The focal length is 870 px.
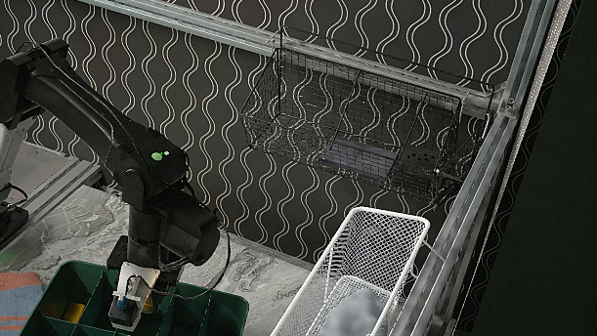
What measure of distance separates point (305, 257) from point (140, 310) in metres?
0.507

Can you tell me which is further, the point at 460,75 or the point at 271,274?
the point at 271,274

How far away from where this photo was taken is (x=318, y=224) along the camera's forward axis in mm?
1563

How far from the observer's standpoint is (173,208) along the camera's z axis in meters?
1.121

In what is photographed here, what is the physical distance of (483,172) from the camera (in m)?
1.146

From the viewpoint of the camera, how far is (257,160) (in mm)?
1543

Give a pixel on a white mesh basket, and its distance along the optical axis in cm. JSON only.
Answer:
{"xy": [408, 263], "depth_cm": 91.4}

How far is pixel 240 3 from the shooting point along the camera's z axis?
1.391 meters

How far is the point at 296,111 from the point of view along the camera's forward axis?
145.8 centimetres

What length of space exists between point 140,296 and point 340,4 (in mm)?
531

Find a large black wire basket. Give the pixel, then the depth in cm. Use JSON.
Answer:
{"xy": [460, 108], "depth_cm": 130.0}

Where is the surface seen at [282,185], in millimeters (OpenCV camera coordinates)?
(-28, 31, 1549)

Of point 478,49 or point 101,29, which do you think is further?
point 101,29

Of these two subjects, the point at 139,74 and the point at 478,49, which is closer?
the point at 478,49

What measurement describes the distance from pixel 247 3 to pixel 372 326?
2.039ft

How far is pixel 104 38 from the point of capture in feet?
5.043

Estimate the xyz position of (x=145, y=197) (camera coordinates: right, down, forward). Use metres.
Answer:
(-0.197, 0.038, 1.106)

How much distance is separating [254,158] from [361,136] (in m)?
0.239

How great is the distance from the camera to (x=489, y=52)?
1280mm
